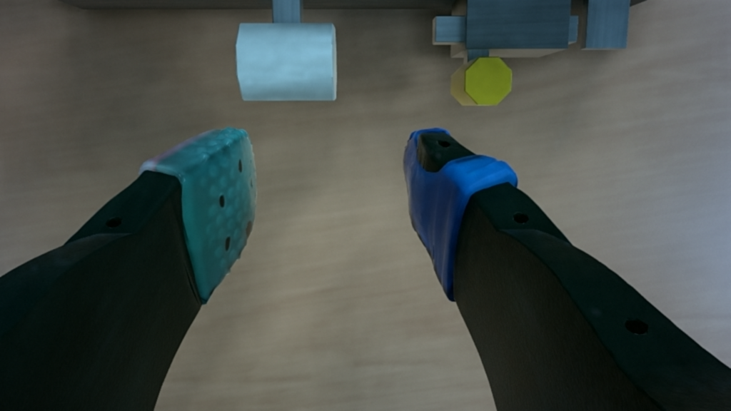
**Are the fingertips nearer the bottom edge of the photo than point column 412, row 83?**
Yes.

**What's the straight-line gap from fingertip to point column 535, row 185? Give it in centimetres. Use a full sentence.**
Measured from the fingertips, point column 535, row 185 is 9.8 cm away.

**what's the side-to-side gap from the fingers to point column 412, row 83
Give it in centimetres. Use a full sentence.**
Laterally, point column 412, row 83 lies away from the gripper tips by 2.4 cm right.

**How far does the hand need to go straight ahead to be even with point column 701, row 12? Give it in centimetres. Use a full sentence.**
The axial distance from the jaws to point column 701, row 12 is 7.9 cm.

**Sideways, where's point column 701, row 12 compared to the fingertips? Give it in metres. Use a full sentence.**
The off-center distance of point column 701, row 12 from the gripper centerline is 0.118 m right.

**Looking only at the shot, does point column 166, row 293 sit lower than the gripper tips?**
Yes.

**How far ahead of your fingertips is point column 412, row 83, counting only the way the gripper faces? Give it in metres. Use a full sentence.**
In the gripper's forward direction, the gap from the tips to point column 412, row 83 measures 0.066 m.

